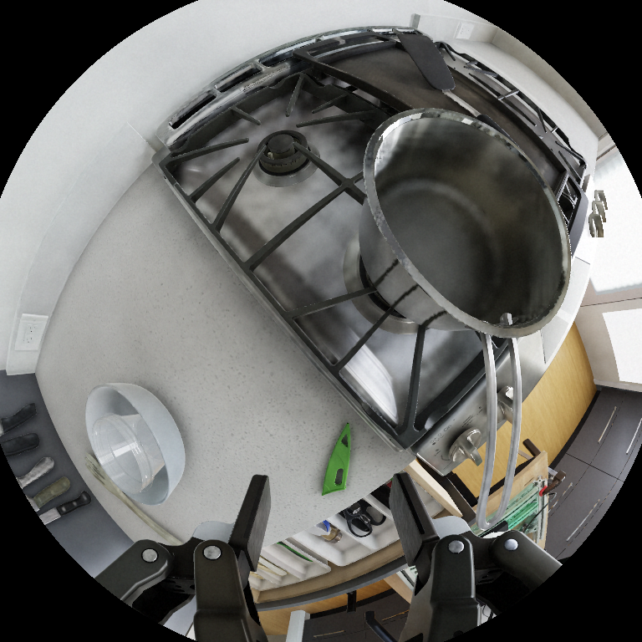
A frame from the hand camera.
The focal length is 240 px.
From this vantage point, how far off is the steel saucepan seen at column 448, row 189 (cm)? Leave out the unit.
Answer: 20.3
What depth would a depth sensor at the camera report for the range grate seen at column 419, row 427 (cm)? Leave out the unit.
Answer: 20.8
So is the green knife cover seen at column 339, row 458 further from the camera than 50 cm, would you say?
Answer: no
